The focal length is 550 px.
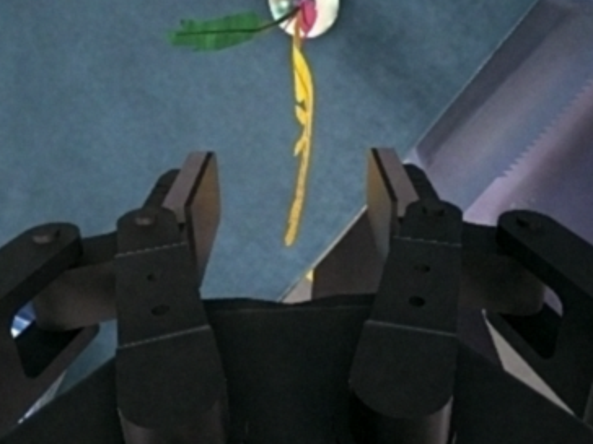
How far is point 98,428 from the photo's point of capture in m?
0.071

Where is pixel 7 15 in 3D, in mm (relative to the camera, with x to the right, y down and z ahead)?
(-172, -124, 326)

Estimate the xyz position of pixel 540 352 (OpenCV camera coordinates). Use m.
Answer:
(0.047, 0.025, 0.106)

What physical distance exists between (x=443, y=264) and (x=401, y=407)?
0.034 metres

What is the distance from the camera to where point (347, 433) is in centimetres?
6.8

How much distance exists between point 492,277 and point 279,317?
4.9cm

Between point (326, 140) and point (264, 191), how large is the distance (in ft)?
0.182

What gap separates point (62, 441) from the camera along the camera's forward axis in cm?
7.0

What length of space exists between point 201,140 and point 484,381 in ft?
0.997

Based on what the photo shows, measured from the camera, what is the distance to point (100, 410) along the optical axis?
0.241 ft

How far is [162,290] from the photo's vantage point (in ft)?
0.281

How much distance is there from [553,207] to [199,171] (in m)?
0.425

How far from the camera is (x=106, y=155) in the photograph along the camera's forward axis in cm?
36.6

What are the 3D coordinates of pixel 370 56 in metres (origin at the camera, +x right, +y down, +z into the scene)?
(0.045, -0.100, 0.322)

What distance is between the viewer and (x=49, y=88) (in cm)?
34.7

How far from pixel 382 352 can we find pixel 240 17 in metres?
0.160

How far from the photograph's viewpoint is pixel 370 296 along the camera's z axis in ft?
0.309

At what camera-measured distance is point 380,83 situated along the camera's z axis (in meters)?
0.329
